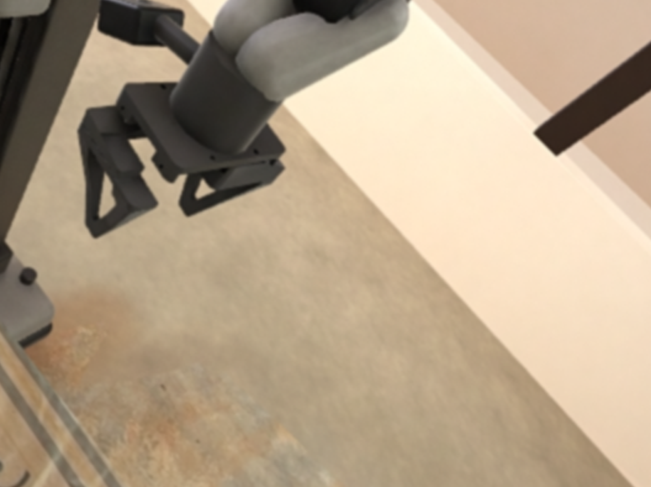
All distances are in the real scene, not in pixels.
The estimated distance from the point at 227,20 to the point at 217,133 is 2 inches.
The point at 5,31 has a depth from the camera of 31 inches.
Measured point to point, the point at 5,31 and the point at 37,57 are 3 inches apart.
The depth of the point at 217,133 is 13 inches.
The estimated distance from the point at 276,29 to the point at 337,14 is 1 inch.
